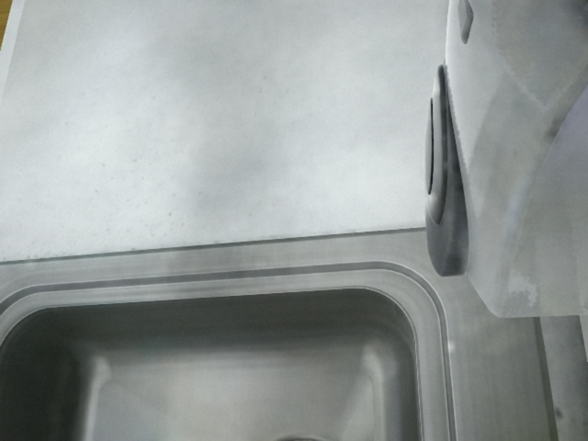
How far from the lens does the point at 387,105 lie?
662 mm

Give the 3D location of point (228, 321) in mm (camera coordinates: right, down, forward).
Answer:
(-69, 105, 684)

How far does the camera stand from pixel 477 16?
0.653 feet

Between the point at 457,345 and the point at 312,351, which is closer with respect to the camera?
the point at 457,345

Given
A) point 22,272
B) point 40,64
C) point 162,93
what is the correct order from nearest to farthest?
point 22,272 < point 162,93 < point 40,64

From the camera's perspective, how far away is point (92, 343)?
742mm

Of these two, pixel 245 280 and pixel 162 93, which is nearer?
pixel 245 280

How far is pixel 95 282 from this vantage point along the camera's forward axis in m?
0.652

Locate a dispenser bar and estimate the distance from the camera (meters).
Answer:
[440, 247], 0.339 meters

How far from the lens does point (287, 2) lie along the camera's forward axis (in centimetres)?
75.0

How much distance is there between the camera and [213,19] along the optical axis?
0.765 metres

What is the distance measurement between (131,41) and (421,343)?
492 mm

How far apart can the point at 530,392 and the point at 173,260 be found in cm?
34.4

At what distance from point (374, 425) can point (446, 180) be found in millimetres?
433

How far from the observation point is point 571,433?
0.503m

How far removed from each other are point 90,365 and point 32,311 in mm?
117

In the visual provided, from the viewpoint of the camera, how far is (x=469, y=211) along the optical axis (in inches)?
11.28

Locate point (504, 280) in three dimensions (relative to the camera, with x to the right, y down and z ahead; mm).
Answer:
(95, 27, 294)
